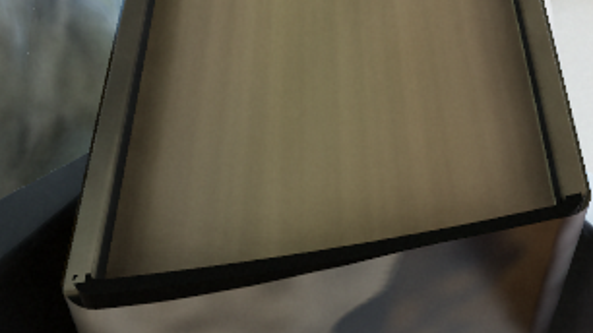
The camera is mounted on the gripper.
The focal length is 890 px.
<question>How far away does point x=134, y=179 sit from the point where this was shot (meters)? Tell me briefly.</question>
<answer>Around 0.096 metres.</answer>
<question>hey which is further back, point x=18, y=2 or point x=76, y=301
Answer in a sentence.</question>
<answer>Point x=18, y=2 is deeper.</answer>
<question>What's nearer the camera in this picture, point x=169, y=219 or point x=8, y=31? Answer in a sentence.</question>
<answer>Point x=169, y=219 is closer.</answer>
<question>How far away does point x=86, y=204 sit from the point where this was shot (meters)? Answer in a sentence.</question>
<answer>The camera is 0.090 metres from point x=86, y=204.</answer>
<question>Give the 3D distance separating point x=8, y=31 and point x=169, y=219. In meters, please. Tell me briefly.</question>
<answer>Approximately 0.125 metres.</answer>
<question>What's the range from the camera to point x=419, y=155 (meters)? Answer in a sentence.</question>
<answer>I'd say 0.097 metres.</answer>
